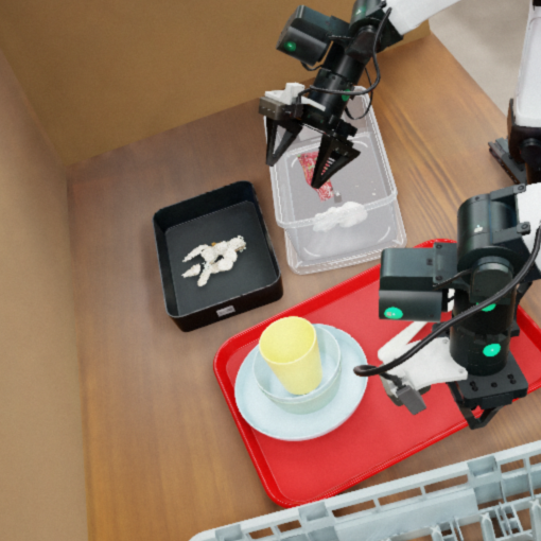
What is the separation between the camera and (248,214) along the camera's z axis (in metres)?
1.472

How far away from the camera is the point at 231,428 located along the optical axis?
46.71 inches

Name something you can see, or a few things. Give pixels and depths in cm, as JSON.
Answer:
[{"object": "yellow cup", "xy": [291, 343], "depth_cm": 117.7}, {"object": "black bin", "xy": [171, 228], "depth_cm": 150.1}]

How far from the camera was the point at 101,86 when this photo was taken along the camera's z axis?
5.319 feet

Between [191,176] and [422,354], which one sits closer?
[422,354]

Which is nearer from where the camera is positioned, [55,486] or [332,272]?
[55,486]

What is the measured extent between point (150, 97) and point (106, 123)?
10.4cm

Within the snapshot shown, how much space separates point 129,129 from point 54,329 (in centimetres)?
55.9

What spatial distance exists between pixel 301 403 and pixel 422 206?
0.430 metres

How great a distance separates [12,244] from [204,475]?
1.372 ft

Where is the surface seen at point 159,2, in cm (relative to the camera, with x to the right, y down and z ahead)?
(-20.6, -49.5, 153.4)

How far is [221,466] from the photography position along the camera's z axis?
1150 mm

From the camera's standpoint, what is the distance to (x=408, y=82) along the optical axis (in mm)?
1619

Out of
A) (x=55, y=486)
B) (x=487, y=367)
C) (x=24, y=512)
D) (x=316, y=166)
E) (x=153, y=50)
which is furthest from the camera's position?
(x=153, y=50)

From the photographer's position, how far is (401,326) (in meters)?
1.220

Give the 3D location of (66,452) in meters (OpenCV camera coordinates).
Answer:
(-0.268, 0.236, 1.155)

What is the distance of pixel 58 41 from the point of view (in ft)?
5.058

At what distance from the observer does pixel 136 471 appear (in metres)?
1.180
